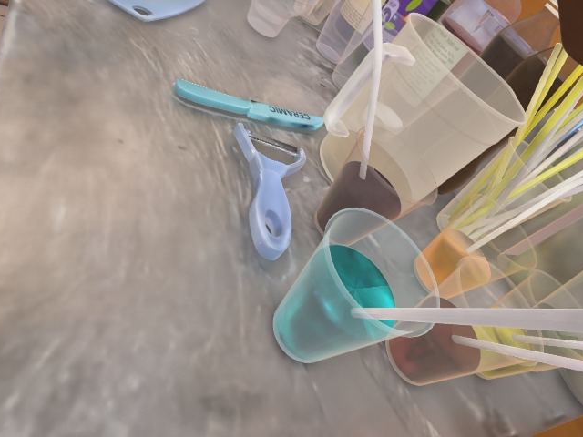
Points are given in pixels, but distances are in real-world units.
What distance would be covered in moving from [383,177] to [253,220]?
0.383 ft

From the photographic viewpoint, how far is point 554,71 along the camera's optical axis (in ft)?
1.114

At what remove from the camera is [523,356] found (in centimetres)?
21.8

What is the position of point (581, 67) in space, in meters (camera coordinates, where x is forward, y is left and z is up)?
(0.336, -0.249, 0.130)

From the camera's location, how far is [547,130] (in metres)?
0.329

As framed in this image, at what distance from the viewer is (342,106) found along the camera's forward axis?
31.7cm

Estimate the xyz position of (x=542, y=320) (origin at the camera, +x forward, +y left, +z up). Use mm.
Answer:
(95, -61, -25)

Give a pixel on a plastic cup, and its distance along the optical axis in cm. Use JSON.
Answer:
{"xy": [333, 277], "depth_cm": 18.4}

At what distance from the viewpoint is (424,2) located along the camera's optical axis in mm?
510

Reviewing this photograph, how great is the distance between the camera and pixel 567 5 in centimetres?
8.6

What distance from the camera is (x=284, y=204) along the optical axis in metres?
0.304

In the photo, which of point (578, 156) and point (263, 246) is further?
point (578, 156)

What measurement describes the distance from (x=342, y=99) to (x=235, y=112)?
0.101 m

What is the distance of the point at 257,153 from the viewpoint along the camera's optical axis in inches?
12.76

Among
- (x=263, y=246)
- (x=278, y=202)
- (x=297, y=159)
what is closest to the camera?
(x=263, y=246)

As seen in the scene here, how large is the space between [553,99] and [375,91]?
0.658 feet

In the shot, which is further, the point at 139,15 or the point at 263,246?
the point at 139,15
